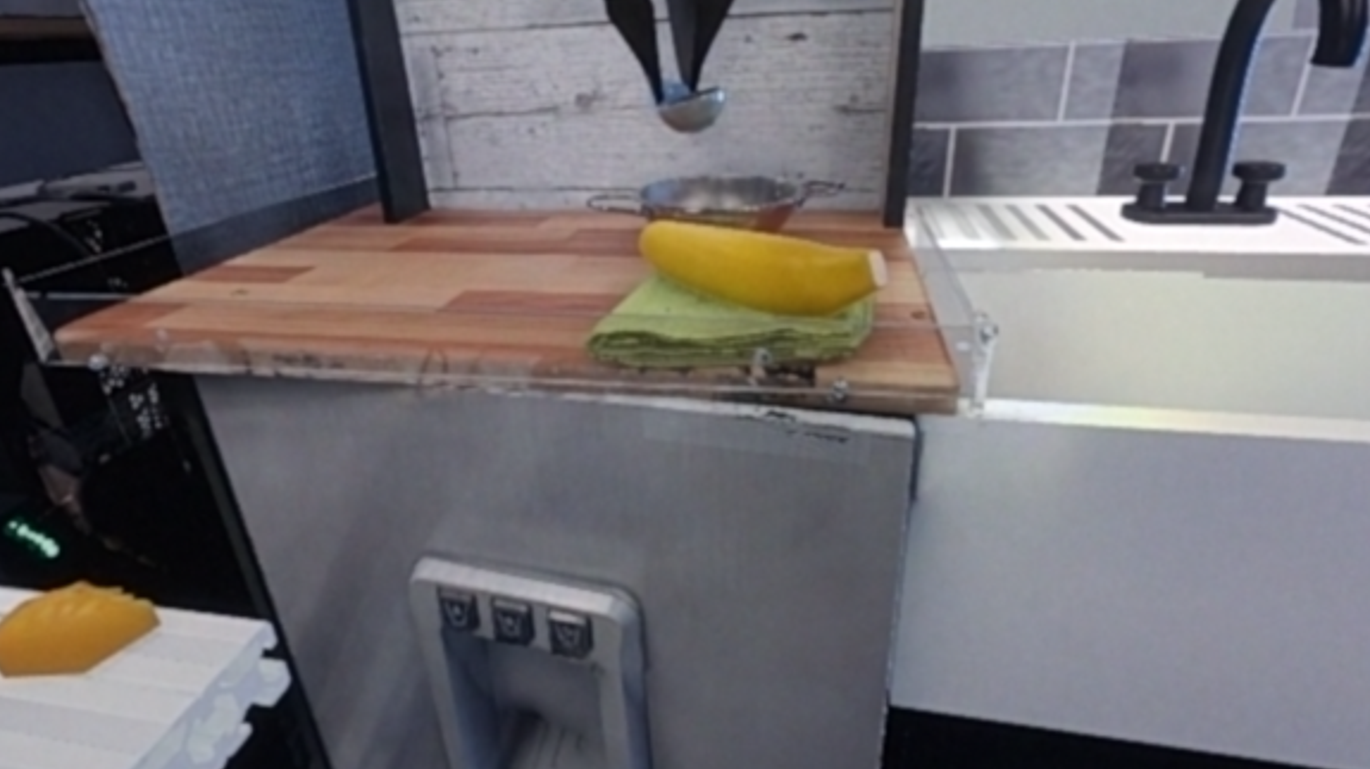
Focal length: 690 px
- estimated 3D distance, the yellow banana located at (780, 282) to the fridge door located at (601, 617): 152 millimeters
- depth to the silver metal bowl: 422 millimeters
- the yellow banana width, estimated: 29 millimeters
